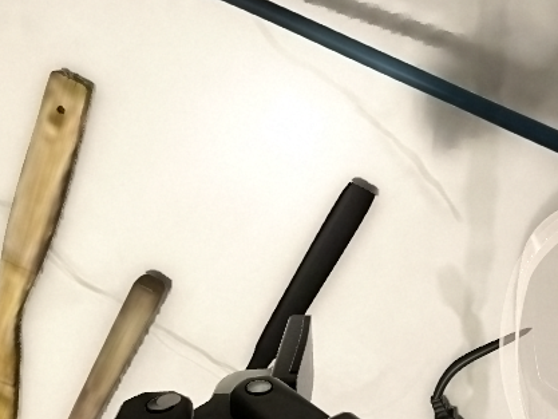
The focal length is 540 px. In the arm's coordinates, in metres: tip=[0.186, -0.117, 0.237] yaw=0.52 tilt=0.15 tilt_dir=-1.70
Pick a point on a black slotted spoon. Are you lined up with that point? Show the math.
Black slotted spoon: pixel (262, 355)
Spot straight below the gripper: (435, 191)
Gap right in the picture ≈ -0.101 m
Gap up in the picture ≈ -0.112 m
Picture right, in the arm's axes = (cos(yaw), sin(yaw)) = (cos(0.52), sin(0.52)) = (0.868, 0.497)
Picture up, in the arm's axes = (-sin(yaw), cos(yaw)) = (-0.497, 0.868)
Move = gap right × picture right + gap up × picture up = -0.101 × (0.868, 0.497) + (-0.112) × (-0.497, 0.868) = (-0.032, -0.147) m
New position = tip + move = (0.186, -0.117) + (-0.032, -0.147) = (0.154, -0.264) m
Length of the move = √((-0.032)² + (-0.147)²) = 0.150 m
Lined up (within 0.02 m)? 0.150 ≥ 0.02, so no
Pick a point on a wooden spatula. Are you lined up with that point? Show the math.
Wooden spatula: pixel (34, 230)
Spot straight below the gripper: (435, 191)
Gap right in the picture ≈ -0.238 m
Gap up in the picture ≈ -0.035 m
Picture right, in the arm's axes = (cos(yaw), sin(yaw)) = (cos(0.52), sin(0.52)) = (0.868, 0.497)
Picture up, in the arm's axes = (-sin(yaw), cos(yaw)) = (-0.497, 0.868)
Move = gap right × picture right + gap up × picture up = -0.238 × (0.868, 0.497) + (-0.035) × (-0.497, 0.868) = (-0.189, -0.149) m
New position = tip + move = (0.186, -0.117) + (-0.189, -0.149) = (-0.003, -0.266) m
Length of the move = √((-0.189)² + (-0.149)²) = 0.241 m
Lined up (within 0.02 m)? 0.241 ≥ 0.02, so no
